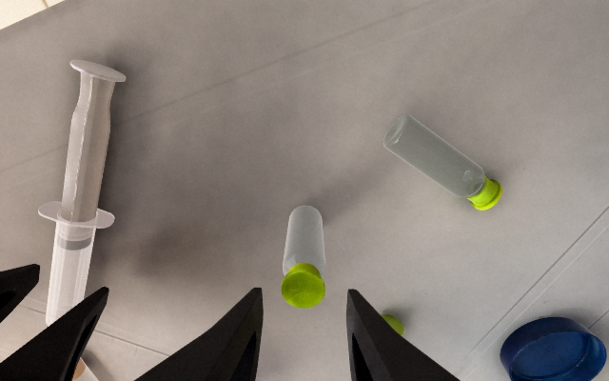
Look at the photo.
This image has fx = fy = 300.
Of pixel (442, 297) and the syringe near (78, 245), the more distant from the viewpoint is pixel (442, 297).
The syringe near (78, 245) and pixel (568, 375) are 33.1 centimetres apart.
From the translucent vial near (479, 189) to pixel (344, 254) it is 8.2 centimetres.
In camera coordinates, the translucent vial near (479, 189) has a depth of 15.0 centimetres.
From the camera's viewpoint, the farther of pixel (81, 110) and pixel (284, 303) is pixel (284, 303).
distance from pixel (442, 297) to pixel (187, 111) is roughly 19.0 centimetres
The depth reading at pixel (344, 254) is 18.5 centimetres.
